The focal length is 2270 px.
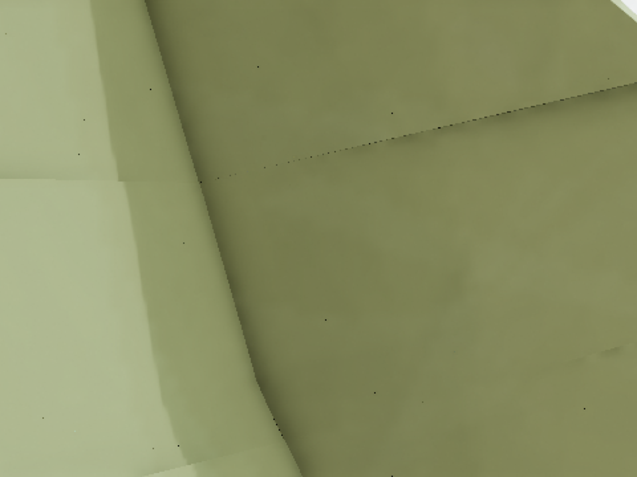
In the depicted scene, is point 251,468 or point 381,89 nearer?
point 251,468

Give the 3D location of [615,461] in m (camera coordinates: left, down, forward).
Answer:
(-0.052, 0.039, 0.396)

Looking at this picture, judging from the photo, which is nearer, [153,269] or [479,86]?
[153,269]

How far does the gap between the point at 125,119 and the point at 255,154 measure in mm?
30

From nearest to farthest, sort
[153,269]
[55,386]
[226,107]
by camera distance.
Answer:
[55,386], [153,269], [226,107]

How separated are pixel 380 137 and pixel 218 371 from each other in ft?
0.179

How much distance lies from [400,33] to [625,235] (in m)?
0.055

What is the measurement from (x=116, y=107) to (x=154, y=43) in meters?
0.024

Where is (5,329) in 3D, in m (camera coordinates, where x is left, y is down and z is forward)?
(0.042, 0.012, 0.307)

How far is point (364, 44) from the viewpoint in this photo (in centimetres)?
39.4

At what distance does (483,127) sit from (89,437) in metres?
0.113

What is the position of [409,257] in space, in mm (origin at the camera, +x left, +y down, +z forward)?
(-16, 3, 391)

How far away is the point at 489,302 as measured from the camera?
0.394m

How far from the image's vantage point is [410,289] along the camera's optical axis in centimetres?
39.0

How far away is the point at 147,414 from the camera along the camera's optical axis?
13.26 inches

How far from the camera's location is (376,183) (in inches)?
15.42

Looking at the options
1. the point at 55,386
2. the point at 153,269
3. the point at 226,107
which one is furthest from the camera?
the point at 226,107

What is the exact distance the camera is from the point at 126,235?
0.350 metres

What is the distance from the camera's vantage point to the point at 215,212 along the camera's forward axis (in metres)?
0.381

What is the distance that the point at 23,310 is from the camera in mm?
313

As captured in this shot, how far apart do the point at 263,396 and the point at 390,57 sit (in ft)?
0.211

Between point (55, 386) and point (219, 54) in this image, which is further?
point (219, 54)

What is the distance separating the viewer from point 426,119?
39.6cm
